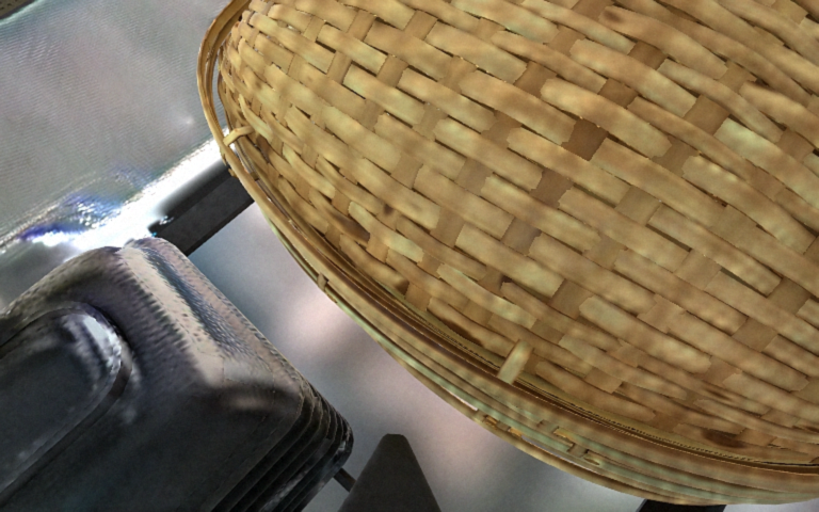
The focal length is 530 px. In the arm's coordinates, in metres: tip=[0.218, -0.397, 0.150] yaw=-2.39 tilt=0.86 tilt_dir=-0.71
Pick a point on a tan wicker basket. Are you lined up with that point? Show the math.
Tan wicker basket: at (384, 139)
Spot straight below the gripper: (417, 485)
Offset right in the image ~ 0.000 m
Offset up in the image ~ 0.045 m
Image right, in the arm's axes = (cos(yaw), sin(yaw)) = (cos(-2.39), sin(-2.39)) = (-0.731, -0.683)
Image up, in the arm's axes = (-sin(yaw), cos(yaw)) = (0.683, -0.731)
Move = offset right * image right + offset up * image up = 0.000 * (-0.731, -0.683) + 0.045 * (0.683, -0.731) = (0.031, -0.033) m
New position = tip + move = (0.218, -0.397) + (0.031, -0.033) = (0.249, -0.430) m
Distance to move = sqrt(0.031**2 + (-0.033)**2) = 0.045 m
Lined up (within 0.02 m)? 0.045 >= 0.02, so no
